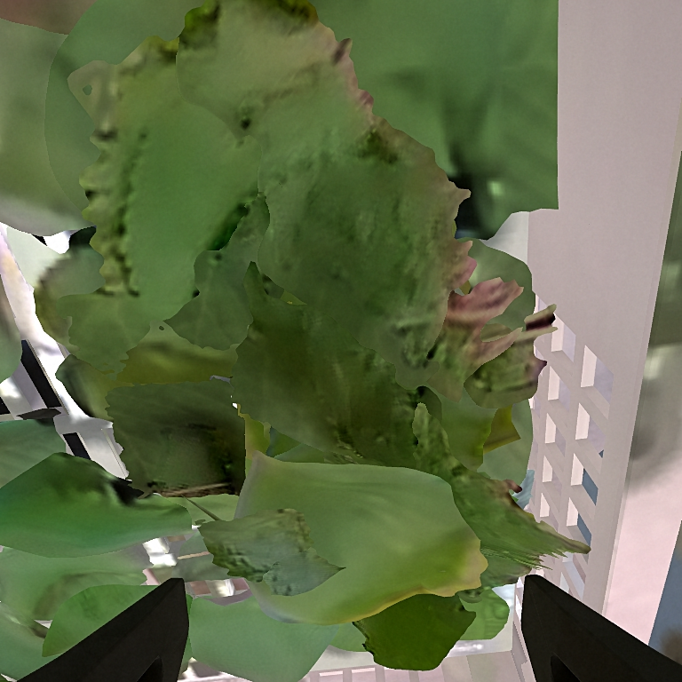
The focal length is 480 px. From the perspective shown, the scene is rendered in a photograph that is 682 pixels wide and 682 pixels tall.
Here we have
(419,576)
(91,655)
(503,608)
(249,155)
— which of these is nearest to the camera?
(91,655)

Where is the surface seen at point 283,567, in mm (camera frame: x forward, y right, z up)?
(117, -14, -55)

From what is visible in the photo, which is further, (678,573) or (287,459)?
(678,573)

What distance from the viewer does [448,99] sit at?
0.420 ft

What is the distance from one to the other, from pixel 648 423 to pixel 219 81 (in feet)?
0.374

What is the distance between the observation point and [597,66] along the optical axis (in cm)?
10.1

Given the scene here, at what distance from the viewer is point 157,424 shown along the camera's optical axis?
128 millimetres

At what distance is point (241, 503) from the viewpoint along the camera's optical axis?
11.4 cm

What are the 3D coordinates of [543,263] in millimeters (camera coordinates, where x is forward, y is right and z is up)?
(146, 62, 24)

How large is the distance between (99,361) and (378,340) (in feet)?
0.207

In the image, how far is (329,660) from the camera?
0.912 ft

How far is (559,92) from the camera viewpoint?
11.9 cm

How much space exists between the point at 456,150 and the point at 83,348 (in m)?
0.108

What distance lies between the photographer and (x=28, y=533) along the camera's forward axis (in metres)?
0.181

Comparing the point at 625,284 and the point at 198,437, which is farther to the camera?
the point at 198,437

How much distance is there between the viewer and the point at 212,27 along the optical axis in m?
0.080

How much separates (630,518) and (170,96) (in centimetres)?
14.1
